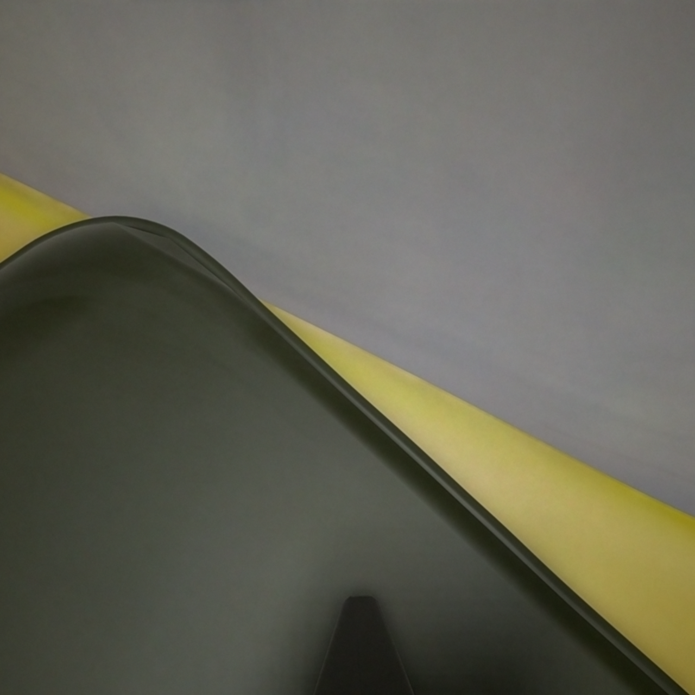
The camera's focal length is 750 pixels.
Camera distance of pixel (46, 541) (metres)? Around 0.127 metres.
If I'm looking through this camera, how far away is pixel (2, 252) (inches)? The depth is 7.1 inches.
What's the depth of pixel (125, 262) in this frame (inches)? It's 5.9 inches away.
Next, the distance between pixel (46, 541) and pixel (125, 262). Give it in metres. I'd say 0.055 metres.
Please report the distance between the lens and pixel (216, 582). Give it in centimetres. Depth: 12.5 centimetres.
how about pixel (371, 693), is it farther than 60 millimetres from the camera Yes.
